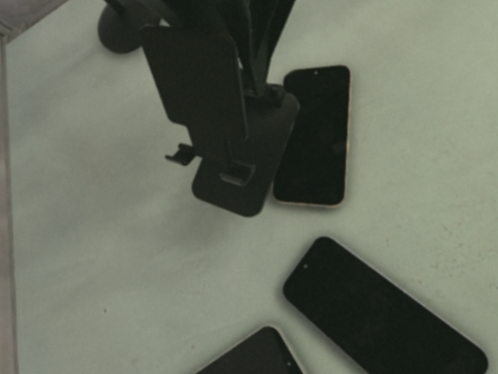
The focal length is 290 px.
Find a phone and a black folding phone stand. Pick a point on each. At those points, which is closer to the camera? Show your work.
Phone: at (371, 339), depth: about 23.1 cm
Black folding phone stand: at (249, 129), depth: about 25.5 cm
Compare the depths: 23.1 < 25.5
Answer: phone
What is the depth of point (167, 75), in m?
0.173
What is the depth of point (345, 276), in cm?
24.7
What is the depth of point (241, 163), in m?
0.201
